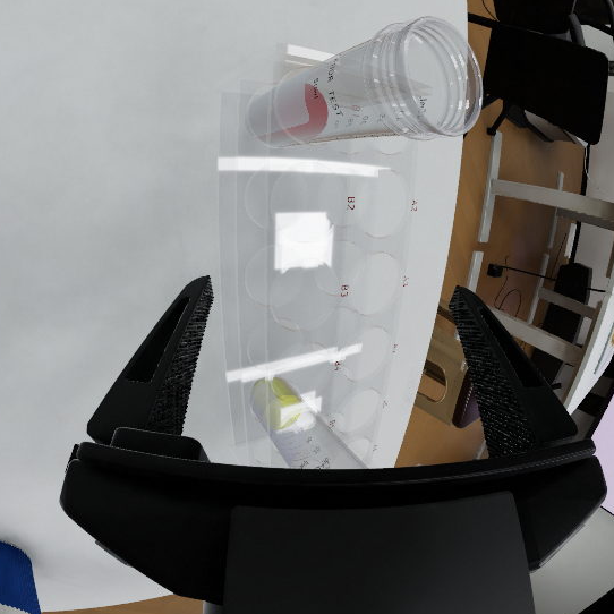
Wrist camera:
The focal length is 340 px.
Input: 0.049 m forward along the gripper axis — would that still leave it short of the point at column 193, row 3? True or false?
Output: True.
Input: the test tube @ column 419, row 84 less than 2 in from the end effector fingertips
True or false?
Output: False.
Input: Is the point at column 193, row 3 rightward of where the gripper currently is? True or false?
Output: False.
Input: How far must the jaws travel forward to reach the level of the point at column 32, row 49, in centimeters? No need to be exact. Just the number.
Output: 4
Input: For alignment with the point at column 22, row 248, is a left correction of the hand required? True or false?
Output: True.
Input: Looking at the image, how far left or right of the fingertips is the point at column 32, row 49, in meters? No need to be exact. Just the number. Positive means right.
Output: -0.14
